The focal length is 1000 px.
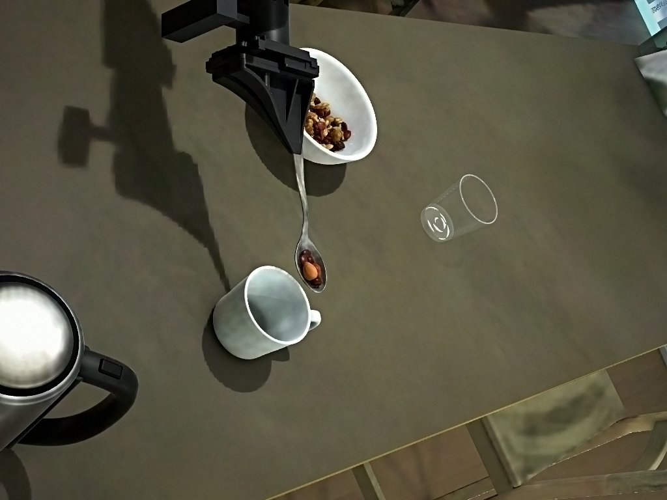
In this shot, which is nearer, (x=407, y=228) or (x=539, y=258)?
(x=407, y=228)

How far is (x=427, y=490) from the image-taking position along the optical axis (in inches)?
100.20

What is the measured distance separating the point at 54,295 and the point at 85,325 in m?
0.23

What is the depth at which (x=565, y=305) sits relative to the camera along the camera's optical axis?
159.8 cm

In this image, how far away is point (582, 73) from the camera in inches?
78.75

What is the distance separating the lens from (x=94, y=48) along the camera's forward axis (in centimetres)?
114.9

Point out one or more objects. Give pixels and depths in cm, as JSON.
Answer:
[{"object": "white cup", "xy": [260, 300], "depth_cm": 113.1}, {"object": "electric kettle", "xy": [46, 319], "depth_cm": 74.7}, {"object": "clear cup", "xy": [464, 206], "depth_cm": 136.4}, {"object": "spoon", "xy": [303, 242], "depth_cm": 107.3}]

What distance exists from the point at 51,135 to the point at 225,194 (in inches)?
8.82

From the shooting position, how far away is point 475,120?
1.65m

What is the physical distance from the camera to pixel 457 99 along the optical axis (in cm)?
163.8

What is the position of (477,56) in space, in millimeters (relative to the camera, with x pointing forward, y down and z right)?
(1741, -337, 250)

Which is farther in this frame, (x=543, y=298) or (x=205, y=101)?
(x=543, y=298)

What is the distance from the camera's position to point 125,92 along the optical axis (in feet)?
3.78

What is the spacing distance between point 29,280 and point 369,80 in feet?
2.73

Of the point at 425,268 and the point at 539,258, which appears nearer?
the point at 425,268

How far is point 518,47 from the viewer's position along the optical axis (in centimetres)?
186.2

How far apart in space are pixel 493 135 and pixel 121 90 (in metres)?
0.73

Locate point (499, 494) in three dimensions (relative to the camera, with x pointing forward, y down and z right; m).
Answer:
(1.850, 0.453, 0.308)
